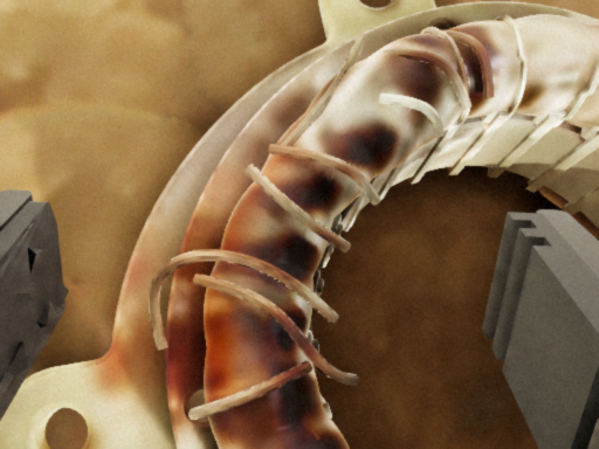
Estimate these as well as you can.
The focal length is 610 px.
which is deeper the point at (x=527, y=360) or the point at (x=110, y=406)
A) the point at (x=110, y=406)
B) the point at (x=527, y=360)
A)
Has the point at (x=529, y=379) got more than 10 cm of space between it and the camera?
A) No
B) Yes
A)
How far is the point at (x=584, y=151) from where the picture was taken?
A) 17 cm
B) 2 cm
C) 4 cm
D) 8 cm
D)
